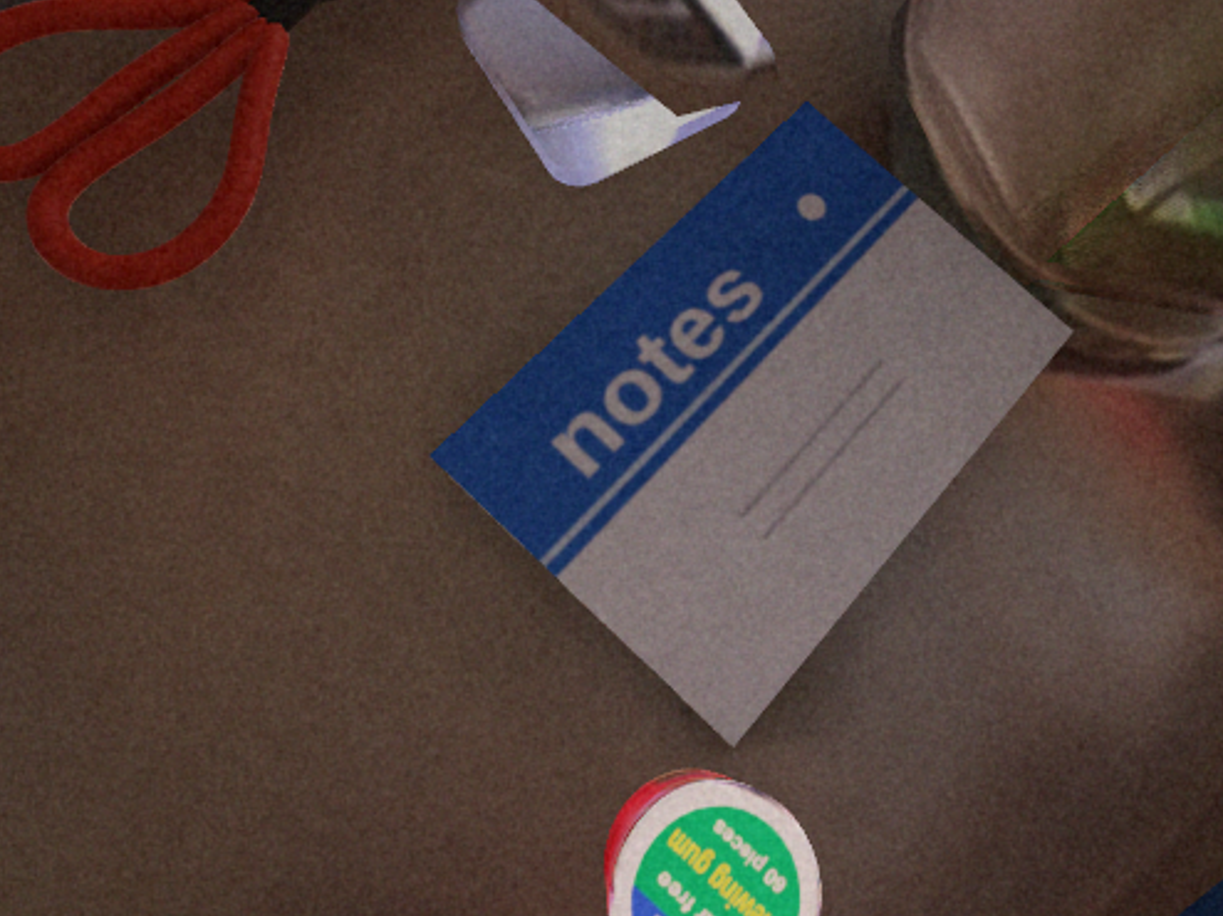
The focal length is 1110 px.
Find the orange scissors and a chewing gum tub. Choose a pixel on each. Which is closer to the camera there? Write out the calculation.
Orange scissors: pixel (251, 28), depth ≈ 39.2 cm
Chewing gum tub: pixel (696, 912), depth ≈ 26.3 cm
Depths: 26.3 < 39.2
Closer to the camera: chewing gum tub
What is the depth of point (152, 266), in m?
0.36
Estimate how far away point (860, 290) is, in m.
0.41
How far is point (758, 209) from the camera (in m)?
0.41
